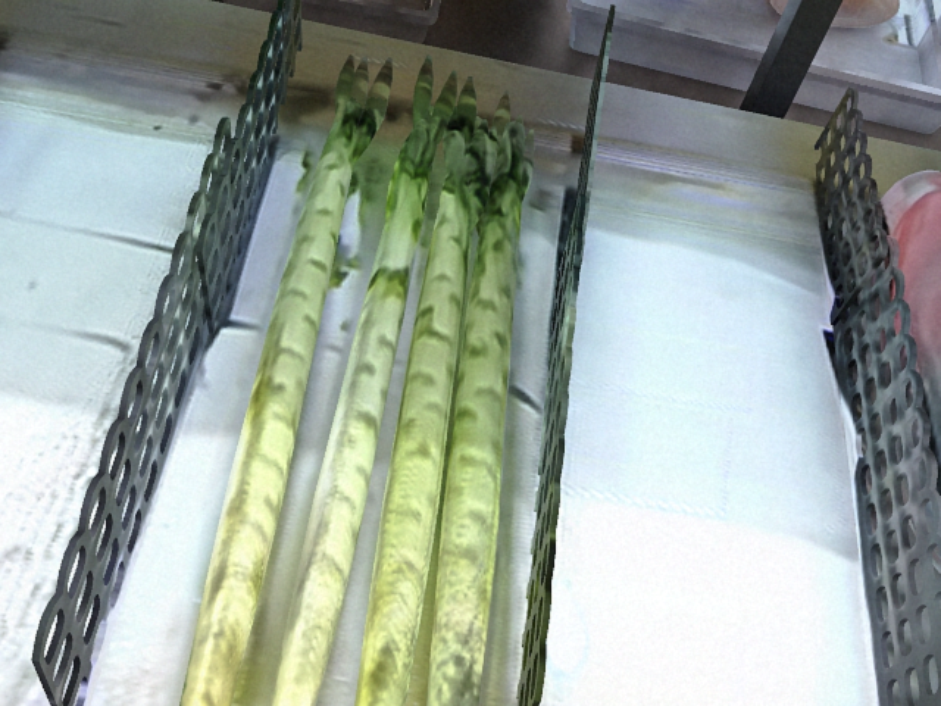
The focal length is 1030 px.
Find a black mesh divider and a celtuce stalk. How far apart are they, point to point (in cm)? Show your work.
Black mesh divider: pixel (219, 244), depth ≈ 83.2 cm
Celtuce stalk: pixel (268, 440), depth ≈ 76.7 cm
Difference across the image ≈ 16.1 cm
Depth difference = 83.2 − 76.7 = 6.5 cm
Distance = √(difference across the image² + depth difference²) = √(16.1² + 6.5²) = 17.4 cm
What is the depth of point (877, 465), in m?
0.819
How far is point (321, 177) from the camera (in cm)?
92.3
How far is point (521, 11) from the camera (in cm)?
132.6
